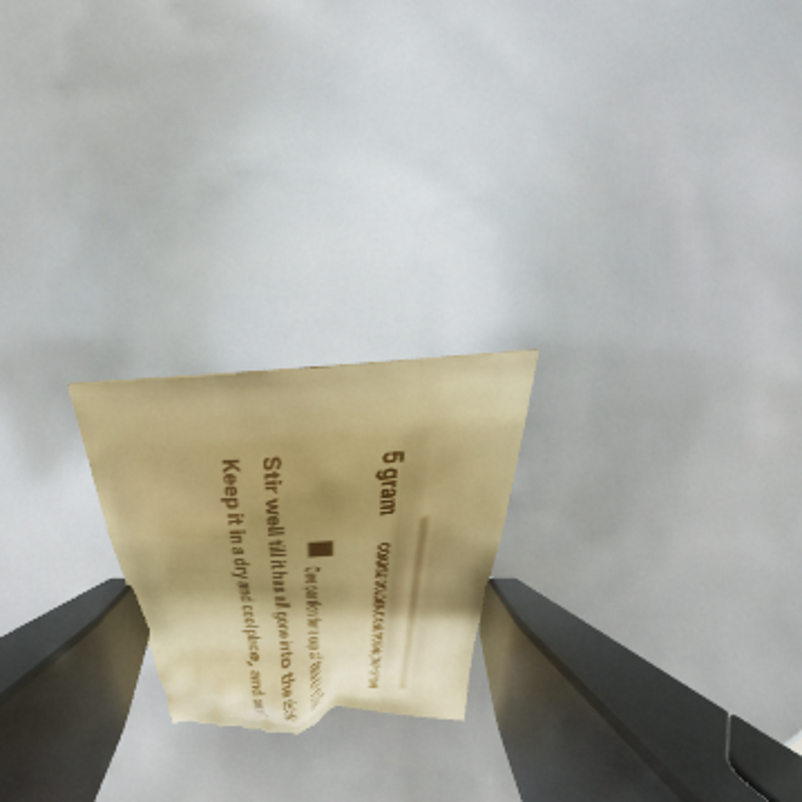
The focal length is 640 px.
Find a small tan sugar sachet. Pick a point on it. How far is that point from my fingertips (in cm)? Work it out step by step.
Where the fingertips would meet: at (319, 598), depth ≈ 9.0 cm
Small tan sugar sachet: at (206, 492), depth ≈ 7.3 cm
Forward = object depth − fingertip depth = 7.3 − 9.0 = -1.7 cm
Right of the fingertips ≈ -1.2 cm
Down from the fingertips ≈ -1.5 cm
Distance = √(forward² + right² + down²) = √((-1.7)² + (-1.2)² + (-1.5)²) = 2.6 cm
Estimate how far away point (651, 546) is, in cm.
13.5
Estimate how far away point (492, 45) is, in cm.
9.0
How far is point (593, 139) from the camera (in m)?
0.099
